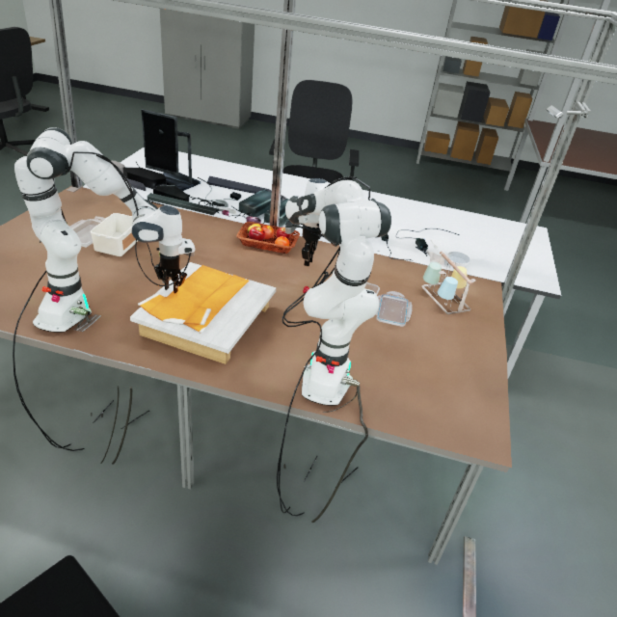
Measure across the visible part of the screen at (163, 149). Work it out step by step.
Actual size: about 28.8 cm
Opposite edges: (144, 153), (190, 144)
Size in the image = sqrt((190 - 144)^2 + (153 - 144)^2) = 47 px
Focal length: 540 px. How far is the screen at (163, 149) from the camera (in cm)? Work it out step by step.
Distance = focal length * actual size / size in the image = 540 * 28.8 / 47 = 330.9 cm
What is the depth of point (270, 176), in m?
3.49
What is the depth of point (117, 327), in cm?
215.1
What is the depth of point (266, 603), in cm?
206.0
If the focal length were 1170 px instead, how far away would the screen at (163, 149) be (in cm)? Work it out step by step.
Distance = focal length * actual size / size in the image = 1170 * 28.8 / 47 = 716.9 cm
